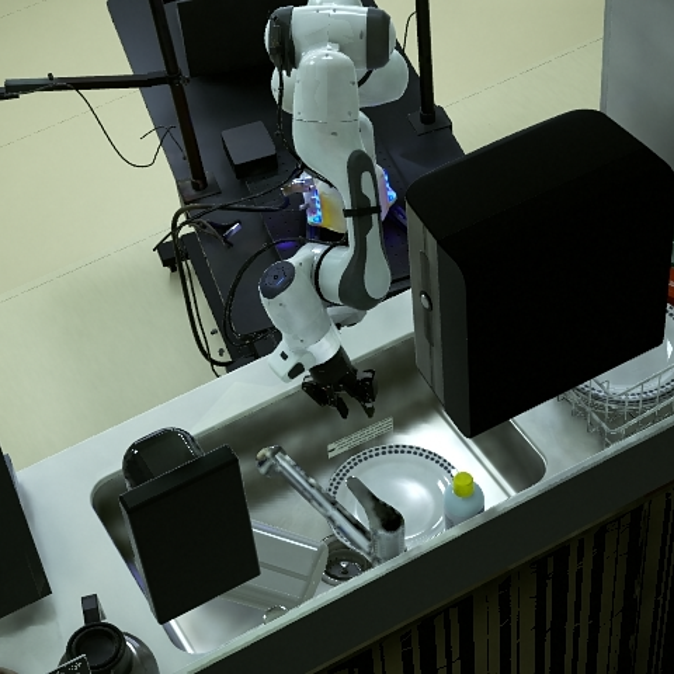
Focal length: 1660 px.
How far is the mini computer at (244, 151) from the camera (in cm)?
349.3
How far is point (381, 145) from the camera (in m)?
3.563
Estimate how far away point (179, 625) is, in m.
2.919
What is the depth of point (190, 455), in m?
2.260
